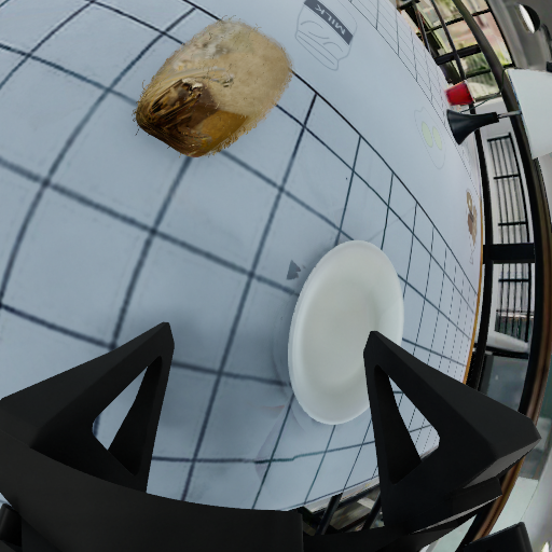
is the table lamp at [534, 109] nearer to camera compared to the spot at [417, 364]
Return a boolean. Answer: false
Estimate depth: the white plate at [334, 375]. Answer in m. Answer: about 0.225m
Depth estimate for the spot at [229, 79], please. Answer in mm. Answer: about 119mm
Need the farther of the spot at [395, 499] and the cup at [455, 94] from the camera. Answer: the cup at [455, 94]
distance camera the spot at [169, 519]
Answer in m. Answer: about 0.028m
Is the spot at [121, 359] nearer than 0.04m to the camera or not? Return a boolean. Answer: false
